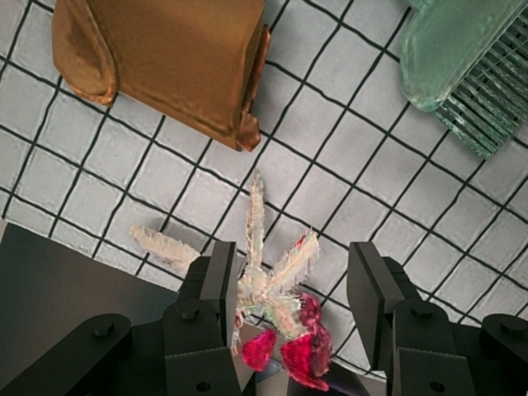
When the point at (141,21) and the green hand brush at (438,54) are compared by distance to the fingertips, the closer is the point at (141,21).
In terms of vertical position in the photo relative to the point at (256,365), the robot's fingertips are further up.
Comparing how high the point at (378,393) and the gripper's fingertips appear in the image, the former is lower.
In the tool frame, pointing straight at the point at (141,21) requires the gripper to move up.
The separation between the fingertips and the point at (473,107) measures 251 millimetres.
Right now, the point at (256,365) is 272 millimetres from the gripper tips.
